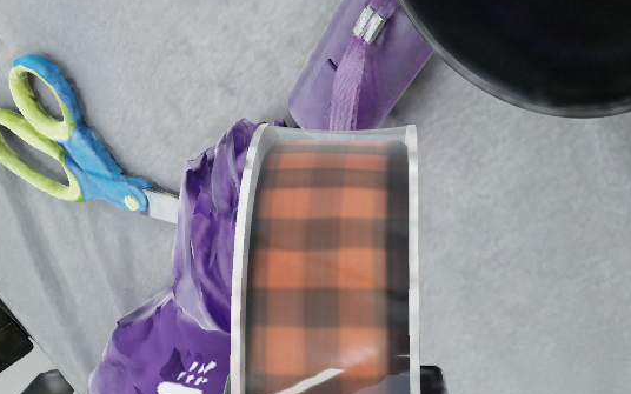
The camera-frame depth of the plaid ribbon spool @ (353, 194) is 6 inches.
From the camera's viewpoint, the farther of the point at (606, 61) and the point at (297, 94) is the point at (297, 94).
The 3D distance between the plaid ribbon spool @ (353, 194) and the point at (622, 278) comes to 10 inches.
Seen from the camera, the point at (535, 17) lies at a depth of 10 inches.
